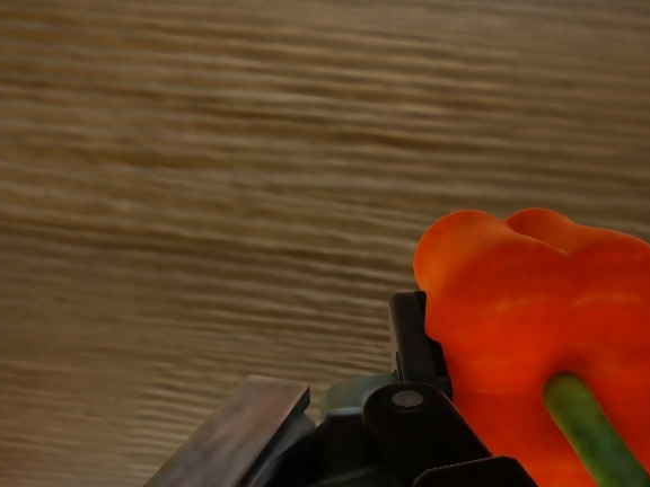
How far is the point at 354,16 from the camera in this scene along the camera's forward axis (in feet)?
0.80

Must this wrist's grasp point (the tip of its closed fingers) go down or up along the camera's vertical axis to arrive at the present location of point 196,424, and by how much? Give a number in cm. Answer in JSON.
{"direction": "down", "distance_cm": 4.2}

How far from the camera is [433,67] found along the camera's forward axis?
0.25 metres

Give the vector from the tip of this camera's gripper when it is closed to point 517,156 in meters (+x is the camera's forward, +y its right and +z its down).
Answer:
(0.092, 0.017, -0.040)

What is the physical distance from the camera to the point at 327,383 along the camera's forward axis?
0.28 metres

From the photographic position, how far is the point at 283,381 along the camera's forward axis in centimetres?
12.0

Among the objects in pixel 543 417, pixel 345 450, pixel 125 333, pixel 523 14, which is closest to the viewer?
pixel 345 450

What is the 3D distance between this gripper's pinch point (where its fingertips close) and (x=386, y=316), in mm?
111

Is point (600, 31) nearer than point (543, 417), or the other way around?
point (543, 417)

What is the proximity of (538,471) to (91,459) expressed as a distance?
186 millimetres

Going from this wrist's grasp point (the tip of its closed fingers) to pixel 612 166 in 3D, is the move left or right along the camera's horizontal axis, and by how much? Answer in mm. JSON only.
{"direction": "right", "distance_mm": 44}

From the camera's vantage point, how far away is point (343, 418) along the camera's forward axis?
5.03 inches

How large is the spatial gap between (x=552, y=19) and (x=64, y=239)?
152 millimetres

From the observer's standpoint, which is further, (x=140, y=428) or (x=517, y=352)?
(x=140, y=428)

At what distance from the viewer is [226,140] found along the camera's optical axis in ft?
0.84

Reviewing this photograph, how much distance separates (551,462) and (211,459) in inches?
2.63

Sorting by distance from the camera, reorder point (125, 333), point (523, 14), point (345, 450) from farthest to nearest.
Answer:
point (125, 333) → point (523, 14) → point (345, 450)

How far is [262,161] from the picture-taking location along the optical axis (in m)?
0.26

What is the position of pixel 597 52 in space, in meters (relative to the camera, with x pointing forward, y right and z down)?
(0.248, 0.075, -0.053)

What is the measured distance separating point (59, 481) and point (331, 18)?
17.2 centimetres

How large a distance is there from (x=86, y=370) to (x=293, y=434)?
0.18 metres

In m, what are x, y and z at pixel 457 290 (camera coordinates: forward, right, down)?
(0.139, 0.020, 0.007)

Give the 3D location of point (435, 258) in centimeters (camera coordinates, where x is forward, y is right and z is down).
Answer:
(16.6, 2.0, 0.3)

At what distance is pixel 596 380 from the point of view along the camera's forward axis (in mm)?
143

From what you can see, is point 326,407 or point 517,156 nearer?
point 326,407

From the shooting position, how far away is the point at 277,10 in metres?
0.24

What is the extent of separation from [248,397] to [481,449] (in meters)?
0.03
